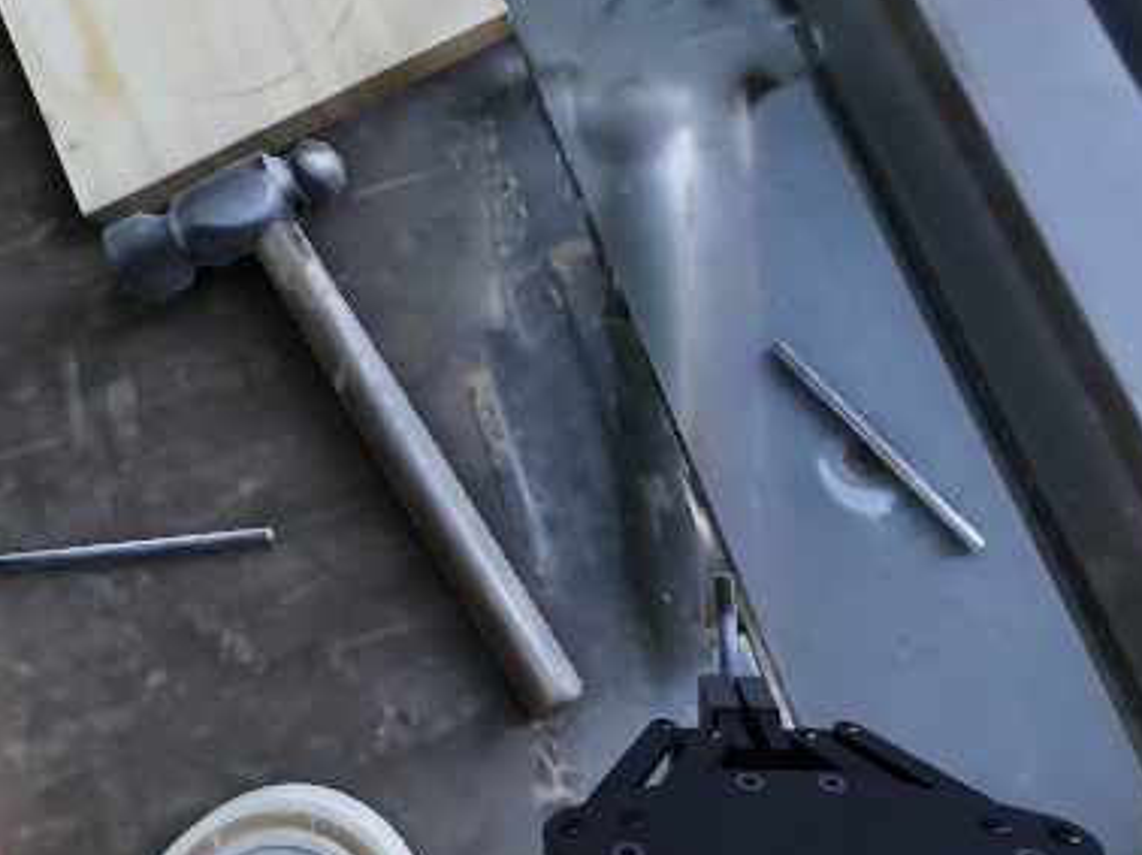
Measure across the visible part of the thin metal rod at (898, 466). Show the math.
Real span ≈ 11.1 cm
Edge pixels: (773, 341), (981, 549)
Span in the image = √((981 - 773)² + (549 - 341)²) = 294 px
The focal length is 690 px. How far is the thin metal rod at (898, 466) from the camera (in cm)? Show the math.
Distance from the camera = focal length · real span / span in the image = 690 · 11.1 / 294 = 26.1 cm
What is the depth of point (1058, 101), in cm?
30.7
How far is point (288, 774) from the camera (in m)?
0.264
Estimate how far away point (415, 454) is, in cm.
26.9
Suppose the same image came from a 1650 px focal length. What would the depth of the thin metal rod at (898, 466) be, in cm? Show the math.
Distance from the camera = focal length · real span / span in the image = 1650 · 11.1 / 294 = 62.3 cm
